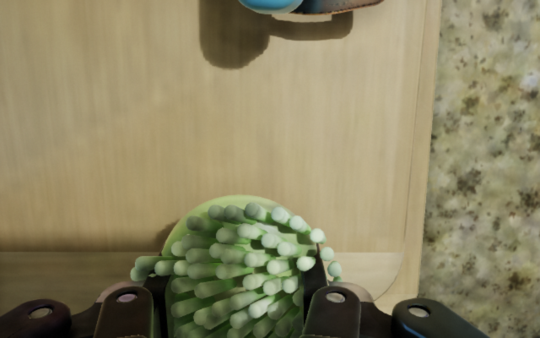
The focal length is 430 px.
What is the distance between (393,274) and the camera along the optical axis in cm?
20.6

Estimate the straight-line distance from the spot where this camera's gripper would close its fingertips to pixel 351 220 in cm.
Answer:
6.7

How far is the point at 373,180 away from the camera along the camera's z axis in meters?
0.194

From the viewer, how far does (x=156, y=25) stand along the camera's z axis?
6.98 inches

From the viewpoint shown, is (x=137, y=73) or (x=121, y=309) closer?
(x=121, y=309)

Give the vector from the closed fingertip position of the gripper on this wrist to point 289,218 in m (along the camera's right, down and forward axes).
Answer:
(0.015, -0.019, -0.030)

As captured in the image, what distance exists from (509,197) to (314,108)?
0.126 metres

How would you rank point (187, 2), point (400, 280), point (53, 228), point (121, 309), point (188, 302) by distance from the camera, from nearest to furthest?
1. point (121, 309)
2. point (188, 302)
3. point (187, 2)
4. point (53, 228)
5. point (400, 280)

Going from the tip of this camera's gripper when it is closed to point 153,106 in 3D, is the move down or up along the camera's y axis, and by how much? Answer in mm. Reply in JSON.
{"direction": "up", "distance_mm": 60}

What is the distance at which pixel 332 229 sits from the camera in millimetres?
200

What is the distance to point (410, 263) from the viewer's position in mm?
223

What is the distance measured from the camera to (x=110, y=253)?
7.97 inches

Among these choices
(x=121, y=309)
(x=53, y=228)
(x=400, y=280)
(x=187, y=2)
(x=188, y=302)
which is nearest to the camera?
(x=121, y=309)

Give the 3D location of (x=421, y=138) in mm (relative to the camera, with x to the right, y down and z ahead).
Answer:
(73, -15, 207)

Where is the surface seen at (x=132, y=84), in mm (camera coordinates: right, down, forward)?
(-59, -36, 183)

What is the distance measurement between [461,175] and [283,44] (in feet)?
0.398

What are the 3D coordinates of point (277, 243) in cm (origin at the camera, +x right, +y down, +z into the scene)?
(0.2, 2.1, 11.8)

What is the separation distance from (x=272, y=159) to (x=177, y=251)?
0.084m

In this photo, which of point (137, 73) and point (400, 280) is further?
point (400, 280)

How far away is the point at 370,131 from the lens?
0.620 ft

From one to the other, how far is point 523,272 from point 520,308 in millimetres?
23

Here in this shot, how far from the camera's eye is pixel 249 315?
4.71 inches

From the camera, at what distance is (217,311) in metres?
0.115

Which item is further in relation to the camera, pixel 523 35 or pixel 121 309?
pixel 523 35

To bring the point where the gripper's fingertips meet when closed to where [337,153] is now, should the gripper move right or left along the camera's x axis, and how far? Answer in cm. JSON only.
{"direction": "right", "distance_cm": 4.0}

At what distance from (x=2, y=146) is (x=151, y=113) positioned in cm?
6.8

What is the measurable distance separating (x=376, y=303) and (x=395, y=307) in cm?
13.7
